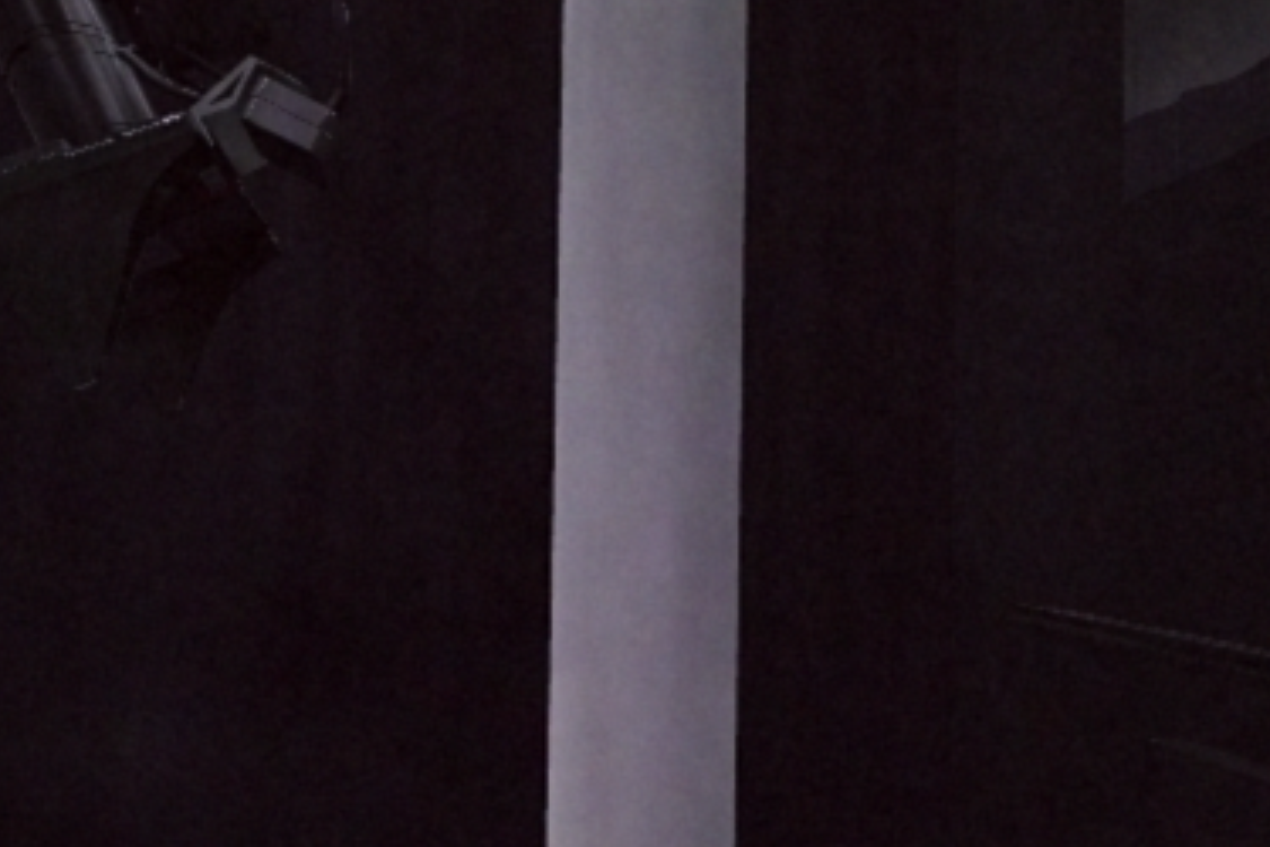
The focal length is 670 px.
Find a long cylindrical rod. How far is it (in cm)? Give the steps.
Position in the image: (618, 482)
Opposite edges: (555, 486), (737, 489)
Size in pixels = sqrt((737 - 555)^2 + (489 - 486)^2) = 182 px
Physical size ≈ 2.0 cm
Distance from the camera = focal length * physical size / size in pixels = 670 * 2.0 / 182 = 7.4 cm
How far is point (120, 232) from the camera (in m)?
0.278
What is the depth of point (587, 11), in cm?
7.3
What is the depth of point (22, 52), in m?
0.307
